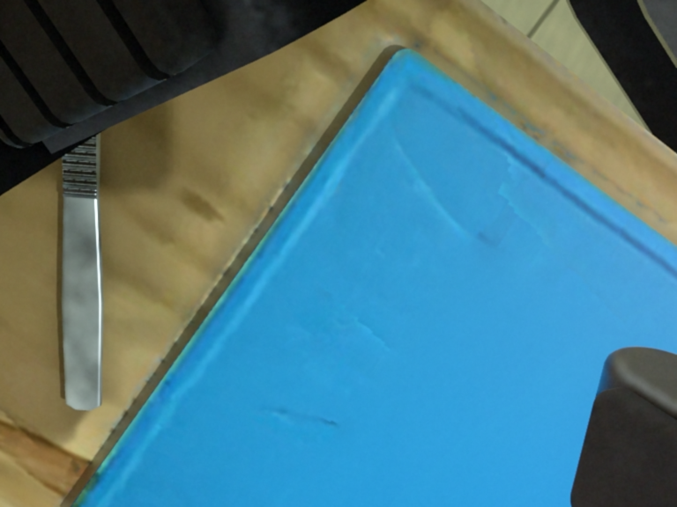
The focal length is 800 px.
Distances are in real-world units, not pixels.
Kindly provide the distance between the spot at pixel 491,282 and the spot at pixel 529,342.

19 mm.

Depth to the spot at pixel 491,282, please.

202 mm.

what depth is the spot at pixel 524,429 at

213 mm.

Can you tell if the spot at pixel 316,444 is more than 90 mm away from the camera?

Yes.

